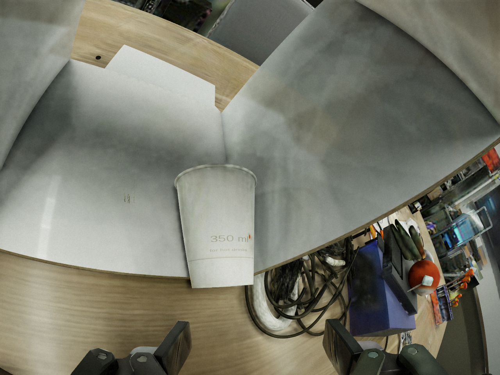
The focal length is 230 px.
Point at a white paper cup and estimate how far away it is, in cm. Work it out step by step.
Location: (215, 257)
Edge pixels: (214, 163), (221, 287)
Size in the image = sqrt((221 - 214)^2 + (287 - 163)^2) = 124 px
True size ≈ 10.9 cm
Depth = focal length * true size / size in the image = 230 * 10.9 / 124 = 20.2 cm
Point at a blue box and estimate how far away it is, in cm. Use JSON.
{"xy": [370, 297], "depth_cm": 35.1}
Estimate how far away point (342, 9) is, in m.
0.211
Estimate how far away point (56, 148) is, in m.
0.187
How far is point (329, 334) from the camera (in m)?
0.107
